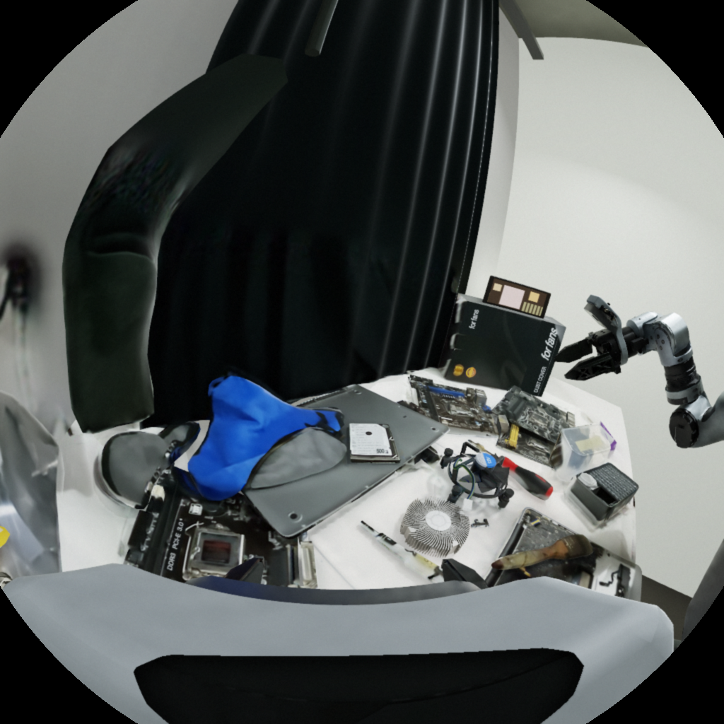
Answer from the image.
1. Is the large black box at pixel (x=483, y=332) less than 2000 mm out from the lens?
Yes
2. Order the silver round finned heatsink at pixel (x=437, y=524) and the dark brown rectangular box at pixel (x=536, y=298) by distance to the camera: which is closest?
The silver round finned heatsink
3. distance camera the silver laptop hard drive at pixel (x=372, y=440)
417 mm
4. is the black motherboard at pixel (x=464, y=406) more distant from the lens than the surface at (x=570, y=486)
Yes
5. Is distance camera to the clear plastic container at pixel (x=587, y=438) smaller than 700 mm?
Yes
6. Can you see whether the surface at (x=263, y=611) or the dark gray rounded pouch at pixel (x=139, y=466) is farther from the camera?
The dark gray rounded pouch at pixel (x=139, y=466)
7. Which of the surface at (x=146, y=483) and the surface at (x=371, y=450) is at the front, depth-wise?
The surface at (x=146, y=483)
